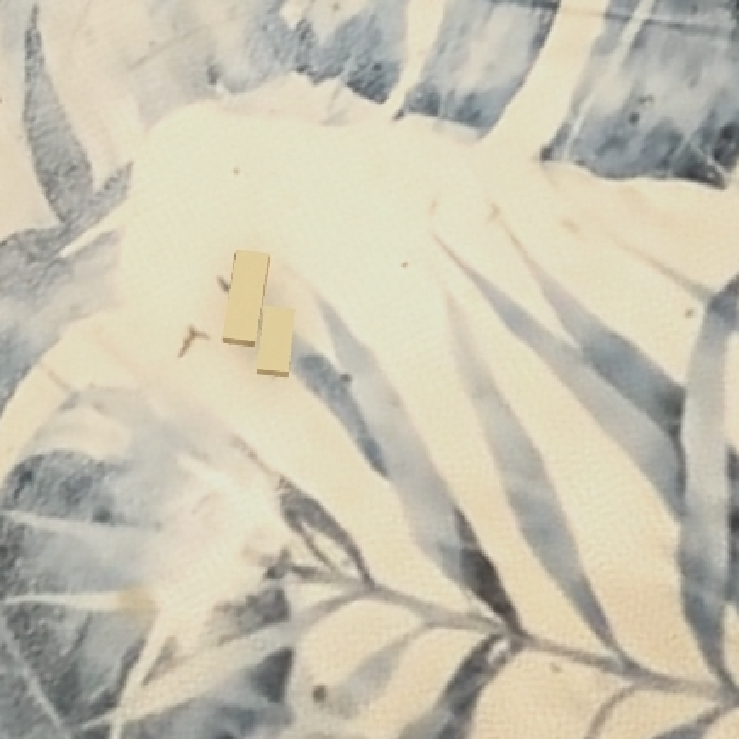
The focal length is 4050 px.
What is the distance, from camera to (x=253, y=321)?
2.815 feet

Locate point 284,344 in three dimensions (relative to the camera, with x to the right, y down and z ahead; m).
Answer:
(-0.018, -0.005, 0.857)

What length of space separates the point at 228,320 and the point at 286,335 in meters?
0.01

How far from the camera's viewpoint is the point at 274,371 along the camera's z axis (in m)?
0.85

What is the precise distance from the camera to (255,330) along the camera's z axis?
2.814 feet

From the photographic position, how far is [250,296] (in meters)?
0.86

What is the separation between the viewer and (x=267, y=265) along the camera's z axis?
2.831 ft

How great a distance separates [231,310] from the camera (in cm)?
85.9

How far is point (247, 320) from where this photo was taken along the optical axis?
858 mm

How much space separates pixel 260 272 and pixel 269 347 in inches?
0.66

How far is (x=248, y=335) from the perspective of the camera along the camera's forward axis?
857mm

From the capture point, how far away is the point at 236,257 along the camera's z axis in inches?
33.96

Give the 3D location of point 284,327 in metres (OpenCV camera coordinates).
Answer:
(-0.018, -0.009, 0.858)

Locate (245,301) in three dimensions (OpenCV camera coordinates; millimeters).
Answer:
(-26, -14, 859)
